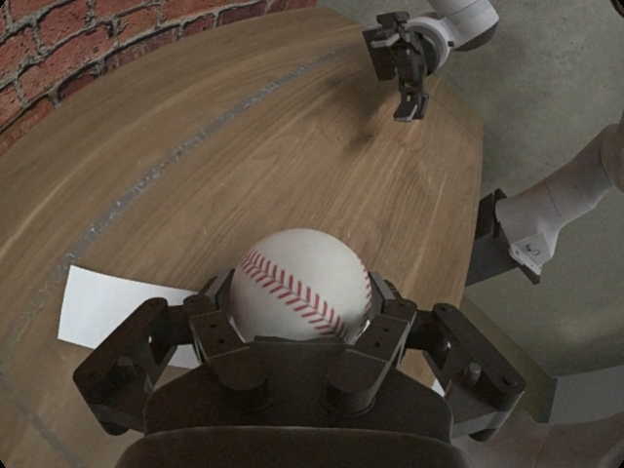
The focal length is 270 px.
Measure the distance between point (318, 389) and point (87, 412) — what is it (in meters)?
0.29

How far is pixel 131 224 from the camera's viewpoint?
0.832 feet

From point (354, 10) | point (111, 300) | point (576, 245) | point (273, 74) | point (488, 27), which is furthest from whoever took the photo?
point (576, 245)

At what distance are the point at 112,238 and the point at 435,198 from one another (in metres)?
0.50

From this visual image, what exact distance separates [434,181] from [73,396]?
0.63 meters

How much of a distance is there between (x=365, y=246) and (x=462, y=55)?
0.83m

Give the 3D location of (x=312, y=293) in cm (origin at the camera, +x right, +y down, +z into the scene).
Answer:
(0.0, 2.4, 10.3)

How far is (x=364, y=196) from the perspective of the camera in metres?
0.39

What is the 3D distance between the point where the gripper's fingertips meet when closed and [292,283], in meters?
0.05

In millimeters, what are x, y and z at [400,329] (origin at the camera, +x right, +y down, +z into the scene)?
(29, 31, 81)

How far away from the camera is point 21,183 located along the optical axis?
0.20 metres

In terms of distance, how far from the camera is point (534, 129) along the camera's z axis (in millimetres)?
674

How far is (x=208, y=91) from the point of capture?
36.9cm

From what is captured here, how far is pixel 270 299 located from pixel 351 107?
0.47 m

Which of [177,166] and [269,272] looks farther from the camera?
[177,166]

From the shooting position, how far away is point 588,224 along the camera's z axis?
0.72m

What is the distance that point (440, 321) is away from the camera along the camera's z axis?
3.72 inches

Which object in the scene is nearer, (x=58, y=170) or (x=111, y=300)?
(x=111, y=300)

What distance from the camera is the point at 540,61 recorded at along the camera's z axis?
50.0cm

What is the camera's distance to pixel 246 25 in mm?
500

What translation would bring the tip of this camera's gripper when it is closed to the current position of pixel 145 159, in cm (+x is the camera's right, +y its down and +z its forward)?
(-20.9, -12.6, 13.6)

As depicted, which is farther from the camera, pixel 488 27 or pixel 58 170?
pixel 488 27

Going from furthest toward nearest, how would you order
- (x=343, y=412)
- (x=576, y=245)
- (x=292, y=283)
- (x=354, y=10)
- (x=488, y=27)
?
(x=576, y=245)
(x=354, y=10)
(x=488, y=27)
(x=292, y=283)
(x=343, y=412)

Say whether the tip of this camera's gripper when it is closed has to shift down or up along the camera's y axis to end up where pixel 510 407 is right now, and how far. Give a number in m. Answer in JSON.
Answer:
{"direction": "down", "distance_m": 0.021}

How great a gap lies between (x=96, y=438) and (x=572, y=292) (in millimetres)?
1916

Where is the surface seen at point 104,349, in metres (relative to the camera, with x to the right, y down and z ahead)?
(-0.068, 0.038, 0.063)

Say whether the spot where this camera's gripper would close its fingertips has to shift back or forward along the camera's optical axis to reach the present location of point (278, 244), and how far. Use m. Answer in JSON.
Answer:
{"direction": "back", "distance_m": 0.035}
